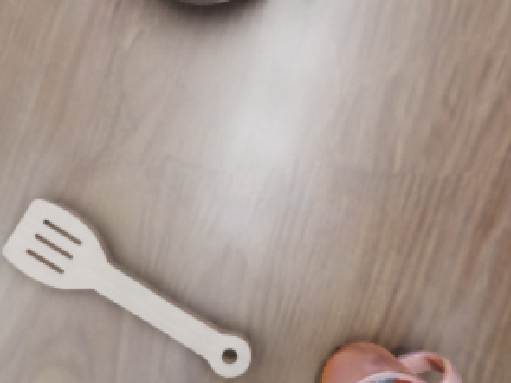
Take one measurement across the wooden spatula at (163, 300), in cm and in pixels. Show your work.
Physical size ≈ 14.9 cm
Opposite edges: (17, 225), (251, 346)
Size in pixels = √((251 − 17)² + (346 − 225)²) = 263 px
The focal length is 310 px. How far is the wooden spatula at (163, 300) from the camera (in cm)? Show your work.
Depth = focal length × physical size ÷ size in pixels = 310 × 14.9 ÷ 263 = 17.6 cm
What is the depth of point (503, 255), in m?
0.190
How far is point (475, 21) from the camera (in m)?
0.184
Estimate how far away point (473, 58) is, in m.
0.185
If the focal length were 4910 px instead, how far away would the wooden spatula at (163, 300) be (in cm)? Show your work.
Depth = focal length × physical size ÷ size in pixels = 4910 × 14.9 ÷ 263 = 278.2 cm
